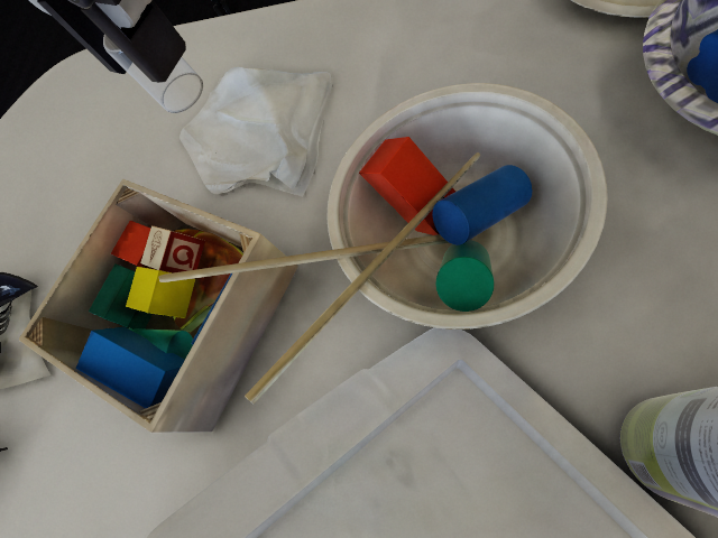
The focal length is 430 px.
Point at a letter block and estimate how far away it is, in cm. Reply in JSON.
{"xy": [187, 258], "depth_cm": 31.0}
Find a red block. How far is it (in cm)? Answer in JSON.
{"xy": [128, 247], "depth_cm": 31.8}
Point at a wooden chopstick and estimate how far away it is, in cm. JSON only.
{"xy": [272, 371], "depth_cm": 21.4}
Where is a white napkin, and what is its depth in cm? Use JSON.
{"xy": [278, 116], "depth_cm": 36.3}
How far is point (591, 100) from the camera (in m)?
0.31
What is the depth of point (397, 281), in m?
0.29
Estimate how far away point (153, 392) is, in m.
0.26
